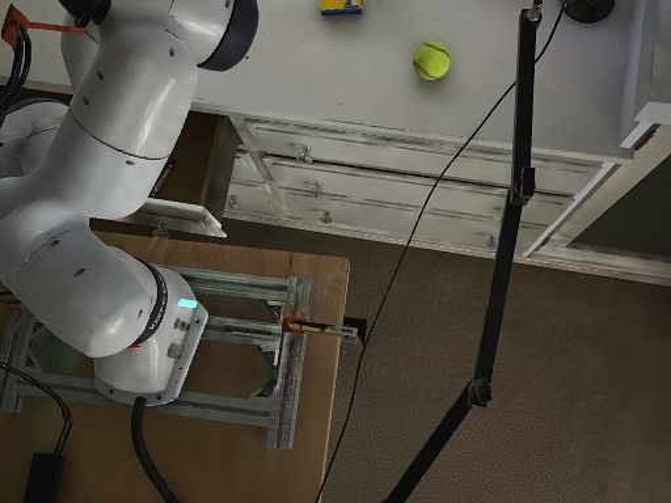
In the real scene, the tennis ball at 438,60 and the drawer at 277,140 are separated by 0.37 metres, point to point.
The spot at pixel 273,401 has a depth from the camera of 1.06 metres.
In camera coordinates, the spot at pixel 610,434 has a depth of 1.81 metres.
